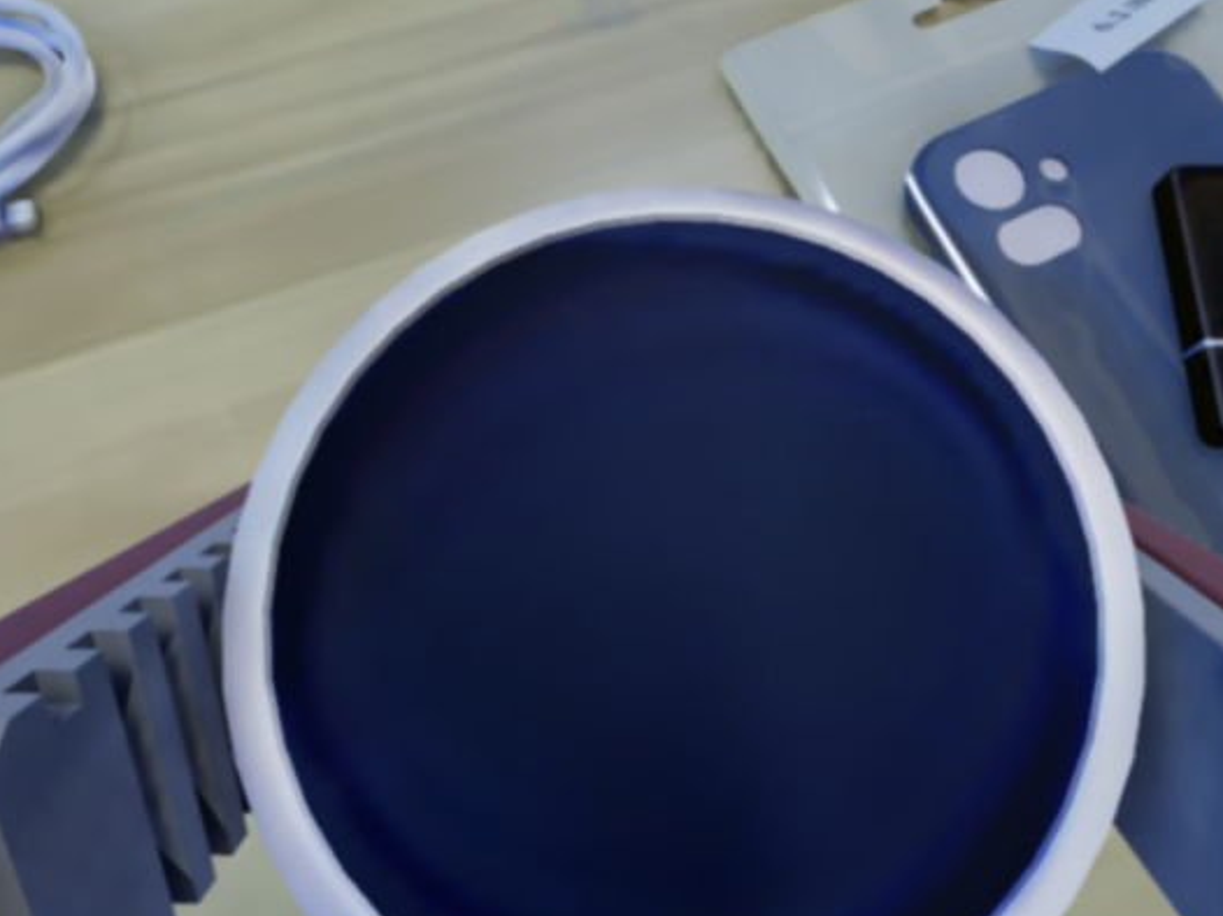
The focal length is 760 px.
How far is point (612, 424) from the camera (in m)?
0.05
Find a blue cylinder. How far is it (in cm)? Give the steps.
Location: (835, 738)
Edges: (223, 649), (1143, 649)
Size in the image = 1143 - 223 = 920 px
Physical size ≈ 5.9 cm
Depth = focal length × physical size / size in the image = 760 × 5.9 / 920 = 4.9 cm
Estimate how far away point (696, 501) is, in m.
0.05
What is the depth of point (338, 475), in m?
0.05
